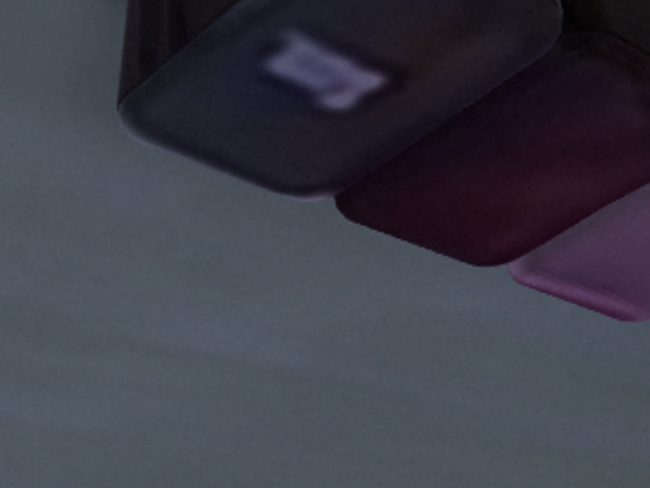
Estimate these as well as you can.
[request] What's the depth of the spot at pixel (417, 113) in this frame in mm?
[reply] 144 mm, roughly.
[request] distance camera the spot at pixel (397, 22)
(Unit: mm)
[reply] It's 131 mm away.
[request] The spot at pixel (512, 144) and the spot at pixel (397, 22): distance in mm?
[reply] 26 mm or so.
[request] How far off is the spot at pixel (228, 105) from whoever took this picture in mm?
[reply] The depth is 141 mm.
